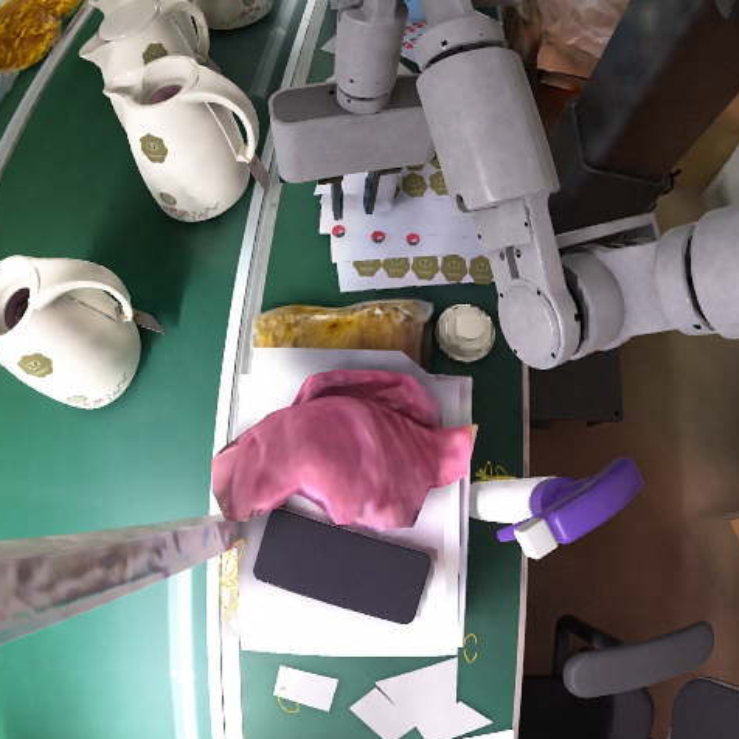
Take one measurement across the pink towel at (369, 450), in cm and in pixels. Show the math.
Physical size ≈ 21.9 cm
Endpoints: (232, 440), (470, 458)
Size in pixels = sqrt((470 - 232)^2 + (458 - 440)^2) = 239 px
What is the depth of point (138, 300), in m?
0.571
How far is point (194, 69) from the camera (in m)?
0.429
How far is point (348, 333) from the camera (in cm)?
53.4
